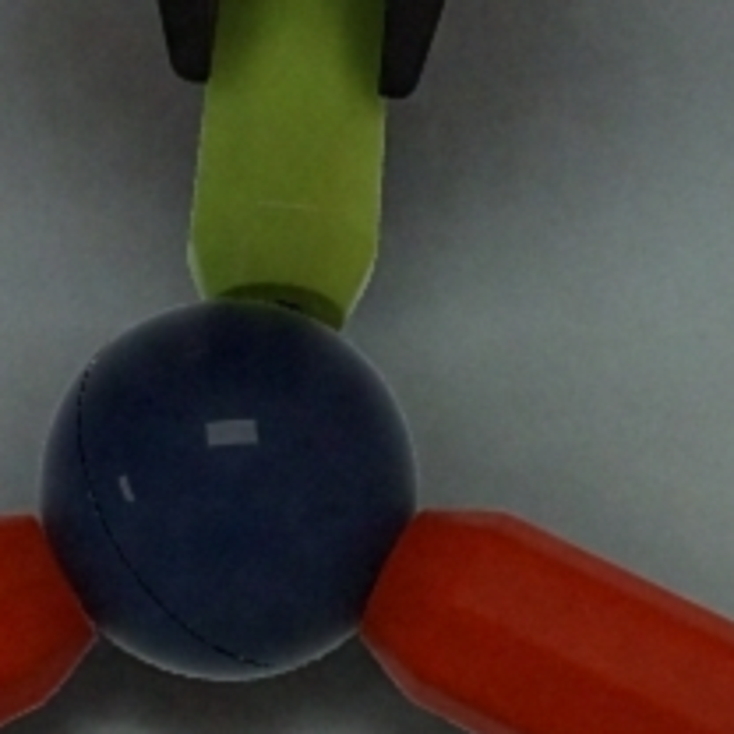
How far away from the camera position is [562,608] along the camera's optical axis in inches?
5.69

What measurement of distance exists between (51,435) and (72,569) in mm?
12

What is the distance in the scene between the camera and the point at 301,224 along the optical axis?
15.9 centimetres

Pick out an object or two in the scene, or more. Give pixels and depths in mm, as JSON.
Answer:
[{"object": "dark blue ball", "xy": [284, 509], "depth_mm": 142}]

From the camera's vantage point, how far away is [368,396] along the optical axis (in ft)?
0.49

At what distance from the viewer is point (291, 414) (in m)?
0.14

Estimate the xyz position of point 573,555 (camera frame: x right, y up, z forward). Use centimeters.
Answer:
(1.8, -1.6, 15.0)

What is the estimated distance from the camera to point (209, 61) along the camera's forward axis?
0.557ft

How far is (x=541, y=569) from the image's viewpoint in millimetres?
146

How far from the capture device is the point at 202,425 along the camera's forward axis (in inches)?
5.59

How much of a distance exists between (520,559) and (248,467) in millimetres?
25

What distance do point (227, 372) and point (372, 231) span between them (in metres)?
0.03

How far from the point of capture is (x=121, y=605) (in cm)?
14.6

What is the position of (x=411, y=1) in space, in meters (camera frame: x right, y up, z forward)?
(0.004, 0.033, 0.160)

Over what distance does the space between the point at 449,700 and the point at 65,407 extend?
42mm
